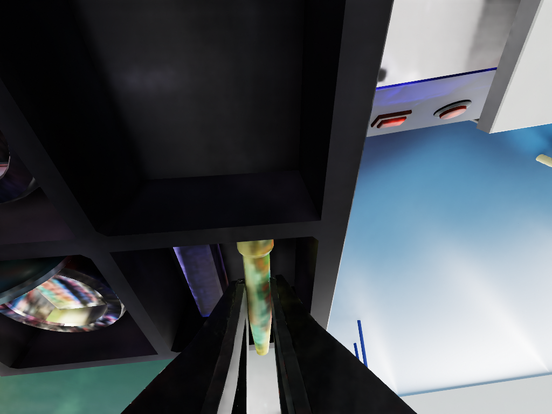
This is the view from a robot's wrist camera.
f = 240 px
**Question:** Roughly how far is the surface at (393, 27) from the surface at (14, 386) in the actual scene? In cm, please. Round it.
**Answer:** 34 centimetres.

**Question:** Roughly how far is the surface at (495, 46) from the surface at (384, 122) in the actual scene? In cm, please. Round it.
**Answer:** 7 centimetres.

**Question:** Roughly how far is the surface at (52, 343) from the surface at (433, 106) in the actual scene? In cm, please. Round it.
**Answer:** 26 centimetres.

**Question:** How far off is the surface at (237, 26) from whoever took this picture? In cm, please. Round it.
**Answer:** 6 centimetres.

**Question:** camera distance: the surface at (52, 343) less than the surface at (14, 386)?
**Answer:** Yes.

